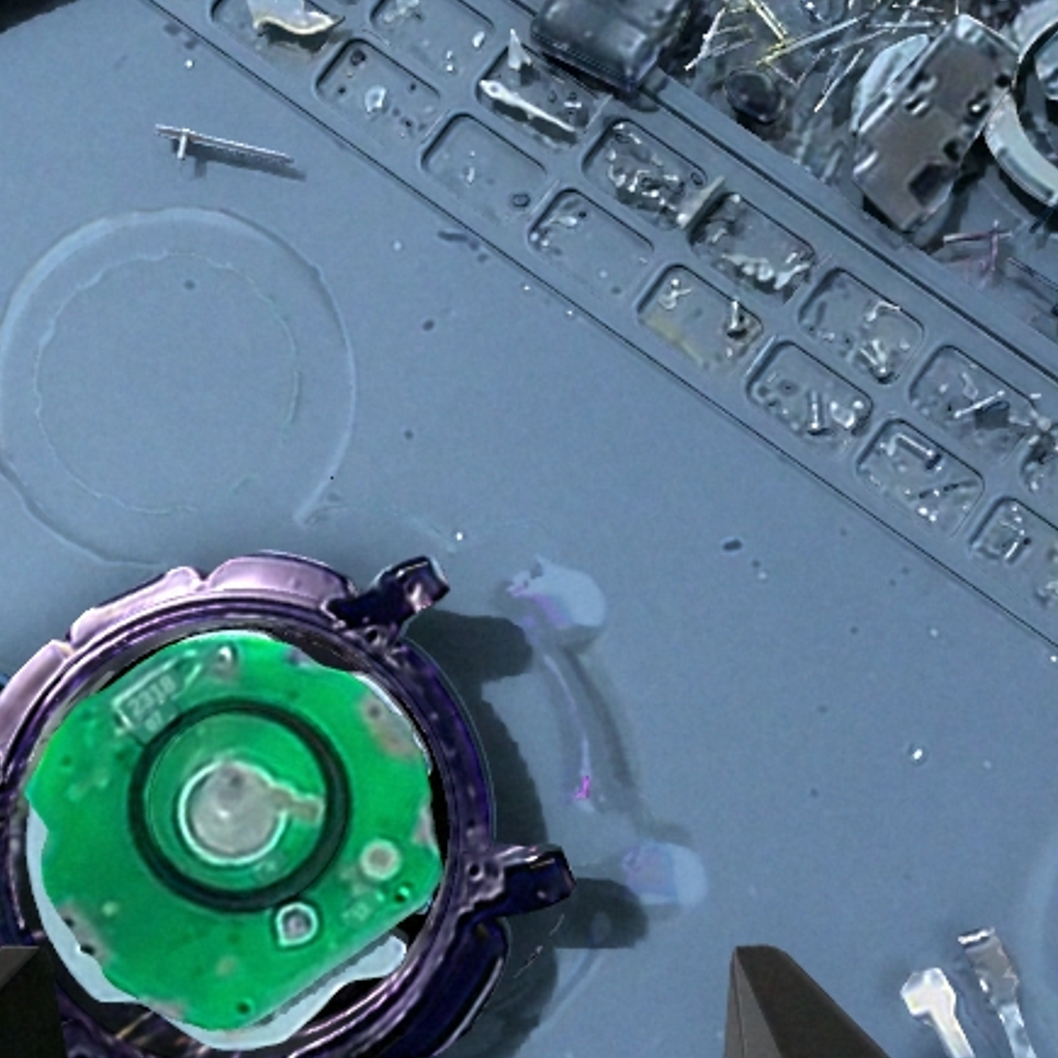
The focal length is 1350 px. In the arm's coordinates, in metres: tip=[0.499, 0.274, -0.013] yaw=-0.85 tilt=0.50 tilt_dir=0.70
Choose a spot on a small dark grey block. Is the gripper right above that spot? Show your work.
Small dark grey block: at (582, 27)
Going straight down, the gripper lands at: (427, 900)
Error right in the image ≈ 0.015 m
Error up in the image ≈ 0.090 m
Image right, in the arm's axes = (cos(yaw), sin(yaw)) = (cos(-0.85), sin(-0.85)) = (0.660, -0.751)
Image up, in the arm's axes = (-sin(yaw), cos(yaw)) = (0.751, 0.660)
Move = error right × image right + error up × image up = 0.015 × (0.660, -0.751) + 0.090 × (0.751, 0.660) = (0.077, 0.048) m
Target = tip + move = (0.499, 0.274) + (0.077, 0.048) = (0.576, 0.322) m
Distance to move = √(0.077² + 0.048²) = 0.091 m
Lined up (within 0.02 m)? 0.091 ≥ 0.02, so no
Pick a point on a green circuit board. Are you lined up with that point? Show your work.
Green circuit board: at (222, 757)
Going straight down, the gripper lands at: (427, 900)
Error right in the image ≈ -0.020 m
Error up in the image ≈ 0.014 m
Image right, in the arm's axes = (cos(yaw), sin(yaw)) = (cos(-0.85), sin(-0.85)) = (0.660, -0.751)
Image up, in the arm's axes = (-sin(yaw), cos(yaw)) = (0.751, 0.660)
Move = error right × image right + error up × image up = -0.020 × (0.660, -0.751) + 0.014 × (0.751, 0.660) = (-0.003, 0.024) m
Target = tip + move = (0.499, 0.274) + (-0.003, 0.024) = (0.496, 0.298) m
Distance to move = √((-0.003)² + 0.024²) = 0.024 m
Lined up (within 0.02 m)? 0.024 ≥ 0.02, so no
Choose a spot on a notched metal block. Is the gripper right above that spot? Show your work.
Notched metal block: at (959, 81)
Going straight down, the gripper lands at: (427, 900)
Error right in the image ≈ 0.057 m
Error up in the image ≈ 0.084 m
Image right, in the arm's axes = (cos(yaw), sin(yaw)) = (cos(-0.85), sin(-0.85)) = (0.660, -0.751)
Image up, in the arm's axes = (-sin(yaw), cos(yaw)) = (0.751, 0.660)
Move = error right × image right + error up × image up = 0.057 × (0.660, -0.751) + 0.084 × (0.751, 0.660) = (0.101, 0.013) m
Target = tip + move = (0.499, 0.274) + (0.101, 0.013) = (0.600, 0.287) m
Distance to move = √(0.101² + 0.013²) = 0.102 m
Lined up (within 0.02 m)? 0.102 ≥ 0.02, so no
